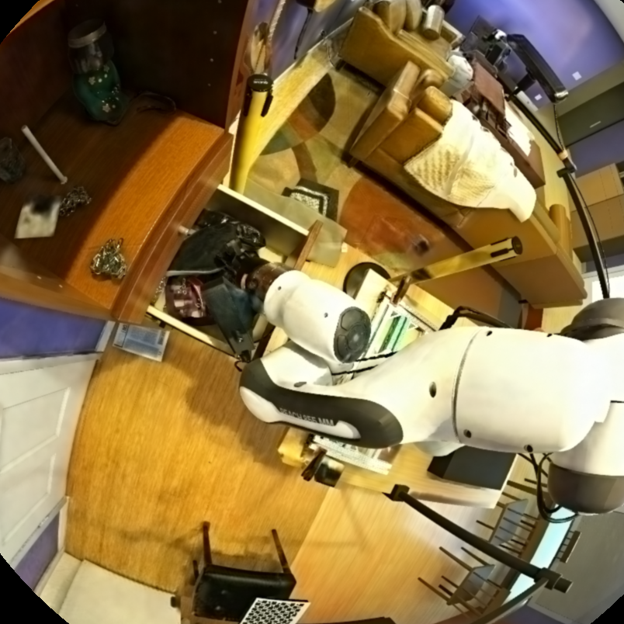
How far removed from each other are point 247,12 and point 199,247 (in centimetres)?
44.9

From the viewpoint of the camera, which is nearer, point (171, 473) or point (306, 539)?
point (171, 473)

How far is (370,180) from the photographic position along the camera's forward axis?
179.0 centimetres

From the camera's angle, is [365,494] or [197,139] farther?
[365,494]

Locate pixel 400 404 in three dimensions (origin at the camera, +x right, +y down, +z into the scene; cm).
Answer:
(7.3, 7.8, 22.4)

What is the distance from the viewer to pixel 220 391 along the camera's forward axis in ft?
4.570

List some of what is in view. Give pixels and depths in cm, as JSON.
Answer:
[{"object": "calibration board", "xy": [270, 618], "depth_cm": 84.1}, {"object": "yellow stanchion post", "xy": [257, 91], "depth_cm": 51.1}, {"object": "chair", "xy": [230, 597], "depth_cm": 82.9}, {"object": "wooden drawer", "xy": [156, 268], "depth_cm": 41.6}]

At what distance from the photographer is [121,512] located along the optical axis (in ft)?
3.659

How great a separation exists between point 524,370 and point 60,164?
2.121 feet

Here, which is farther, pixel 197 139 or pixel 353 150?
pixel 353 150

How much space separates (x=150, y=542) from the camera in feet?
3.736

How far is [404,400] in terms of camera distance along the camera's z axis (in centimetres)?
22.2

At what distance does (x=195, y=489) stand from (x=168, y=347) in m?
0.795

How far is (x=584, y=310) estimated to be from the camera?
18.8cm

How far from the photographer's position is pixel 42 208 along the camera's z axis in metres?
0.288

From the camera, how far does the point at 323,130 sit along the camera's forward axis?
171.2 cm

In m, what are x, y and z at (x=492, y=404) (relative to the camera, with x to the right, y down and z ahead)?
(0.125, 0.067, 0.167)

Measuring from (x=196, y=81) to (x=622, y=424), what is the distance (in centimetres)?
63.3
